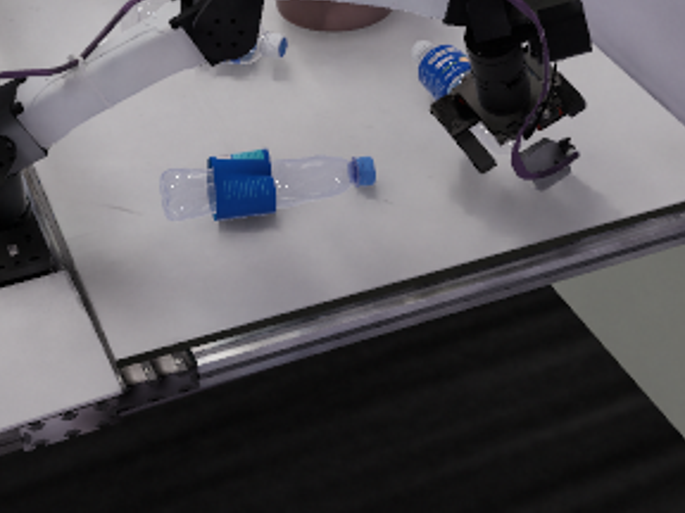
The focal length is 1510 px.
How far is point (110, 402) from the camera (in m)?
1.382
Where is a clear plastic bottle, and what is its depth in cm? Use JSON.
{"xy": [291, 181], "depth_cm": 160.8}
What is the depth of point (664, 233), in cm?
161.8
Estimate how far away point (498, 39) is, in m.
1.517
